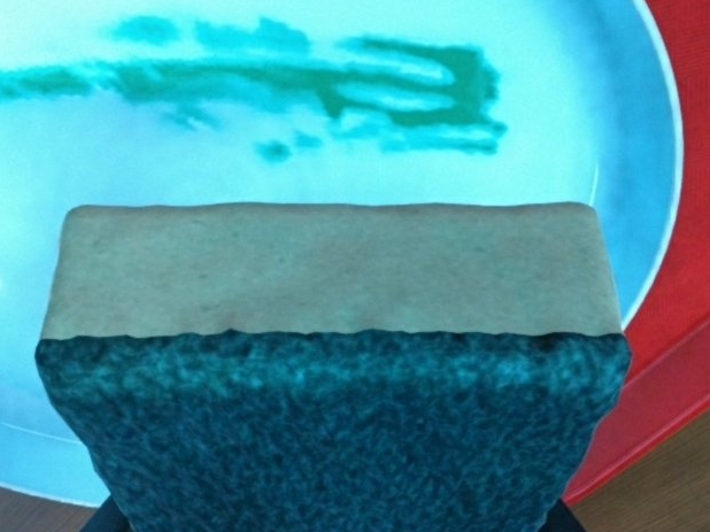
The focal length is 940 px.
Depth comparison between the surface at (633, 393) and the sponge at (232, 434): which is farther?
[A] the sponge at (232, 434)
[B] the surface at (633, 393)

B

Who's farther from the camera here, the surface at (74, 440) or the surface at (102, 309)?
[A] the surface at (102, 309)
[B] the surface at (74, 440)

B

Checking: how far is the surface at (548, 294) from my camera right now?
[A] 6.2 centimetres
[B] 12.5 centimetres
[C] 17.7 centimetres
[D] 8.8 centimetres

D

